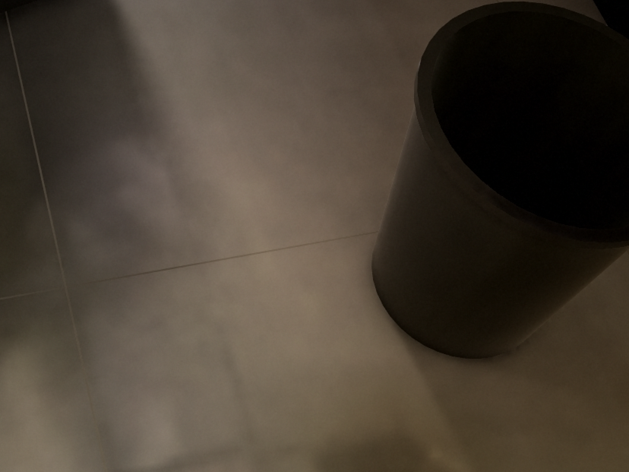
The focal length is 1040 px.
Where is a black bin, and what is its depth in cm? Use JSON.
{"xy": [463, 223], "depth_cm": 85.2}
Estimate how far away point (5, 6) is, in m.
1.090
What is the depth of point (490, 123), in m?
1.046
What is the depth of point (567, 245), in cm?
82.0
